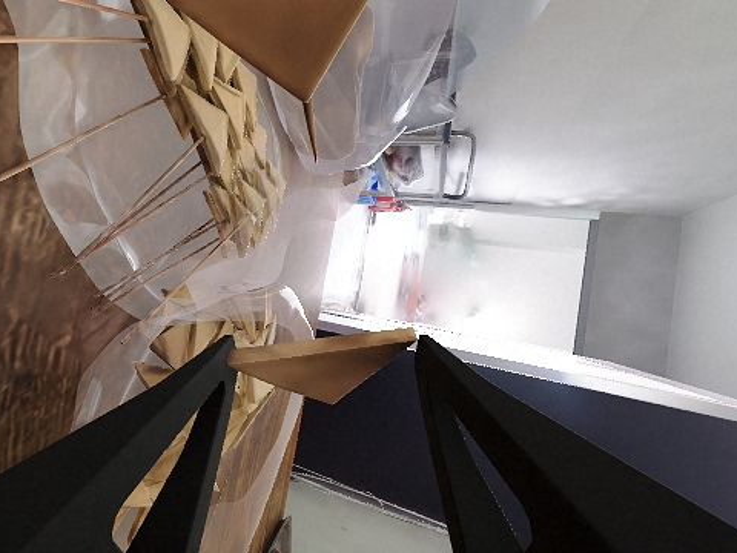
[request] I want to know how far the tan triangular block at <315, 377> is from the camera.
[reply] About 10.8 centimeters.
[request] What's the depth of point <575, 438> in this frame?
[reply] About 6.0 centimeters.
[request] Estimate how far from the lens point <301, 360> is.
[reply] About 10.1 centimeters.
[request] Compute the depth of point <467, 426> in camera coordinates.
[reply] About 7.5 centimeters.
[request] Of point <115, 529> and point <188, 452>, which has the smaller depth?
[reply] Point <188, 452>.
[request] need distance point <301, 360> to the tan triangular block at <315, 377>
[reply] About 1.1 centimeters.
[request] Could you estimate how far point <204, 74> is from the camera?
[reply] About 22.1 centimeters.
[request] From this vantage point, how far off is point <218, 215>?
[reply] About 28.0 centimeters.
